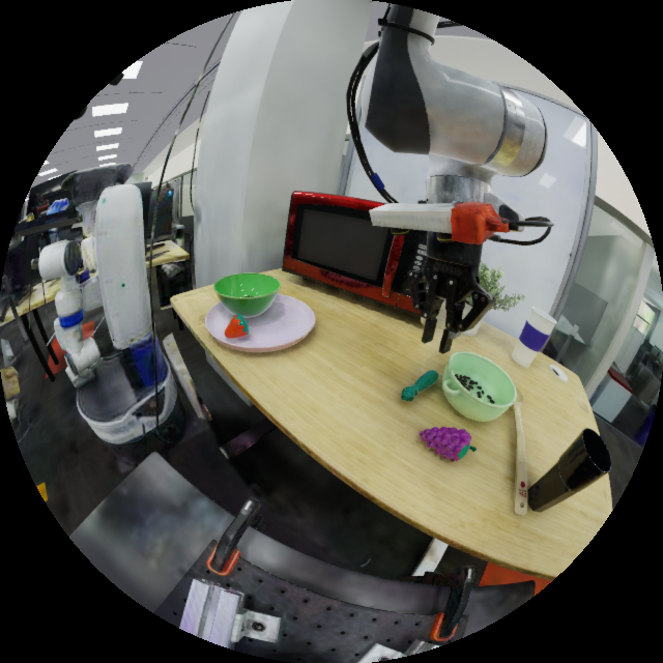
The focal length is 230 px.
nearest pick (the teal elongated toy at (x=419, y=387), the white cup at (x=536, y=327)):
The teal elongated toy.
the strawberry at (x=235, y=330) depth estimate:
415 mm.
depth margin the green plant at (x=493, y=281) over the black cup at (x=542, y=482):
322 mm.
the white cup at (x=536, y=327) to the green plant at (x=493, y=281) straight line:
177 mm.
